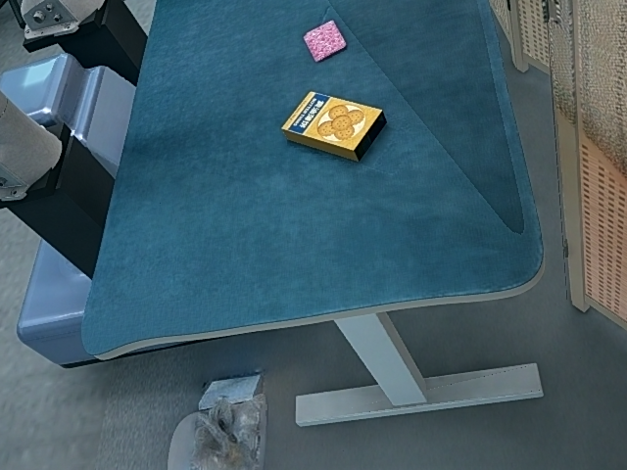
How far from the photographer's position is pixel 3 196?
1.313 m

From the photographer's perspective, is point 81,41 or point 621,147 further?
point 81,41

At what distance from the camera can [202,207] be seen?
1145mm

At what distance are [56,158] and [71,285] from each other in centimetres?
56.2

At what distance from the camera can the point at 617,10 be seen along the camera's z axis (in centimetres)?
87.2

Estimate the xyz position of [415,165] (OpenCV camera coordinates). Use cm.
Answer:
(15.3, -10.4, 103.5)

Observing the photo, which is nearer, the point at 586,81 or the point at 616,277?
the point at 586,81

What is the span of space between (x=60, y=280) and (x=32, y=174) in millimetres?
585

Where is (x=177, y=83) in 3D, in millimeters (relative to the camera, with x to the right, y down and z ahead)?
(-271, -302, 1365)

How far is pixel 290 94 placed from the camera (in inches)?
48.28

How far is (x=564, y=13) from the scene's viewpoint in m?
0.943

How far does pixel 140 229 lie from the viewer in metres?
1.167

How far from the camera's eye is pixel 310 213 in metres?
1.054

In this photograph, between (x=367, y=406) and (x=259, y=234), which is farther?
(x=367, y=406)

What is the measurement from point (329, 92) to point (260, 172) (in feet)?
0.630

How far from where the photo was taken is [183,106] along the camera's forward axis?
1.317 metres

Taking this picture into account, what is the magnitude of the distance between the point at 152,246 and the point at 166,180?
14.0cm
